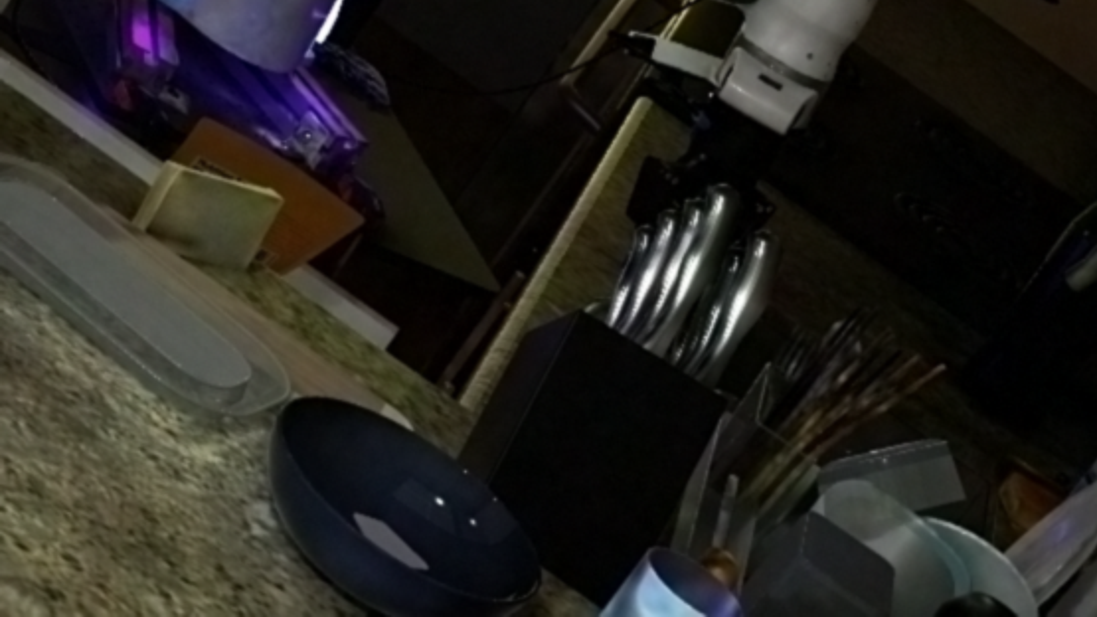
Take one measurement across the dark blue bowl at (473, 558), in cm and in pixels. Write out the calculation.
Actual size ~ 18.0 cm
Opposite edges: (271, 429), (514, 610)
Size in pixels = sqrt((514 - 271)**2 + (610 - 429)**2) = 303 px
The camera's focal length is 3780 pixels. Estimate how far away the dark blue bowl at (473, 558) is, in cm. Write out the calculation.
Distance from the camera = focal length * actual size / size in pixels = 3780 * 18.0 / 303 = 224.6 cm
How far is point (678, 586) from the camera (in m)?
2.311
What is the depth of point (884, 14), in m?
5.049
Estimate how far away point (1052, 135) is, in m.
5.051
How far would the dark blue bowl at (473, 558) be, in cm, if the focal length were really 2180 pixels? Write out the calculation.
Distance from the camera = focal length * actual size / size in pixels = 2180 * 18.0 / 303 = 129.5 cm
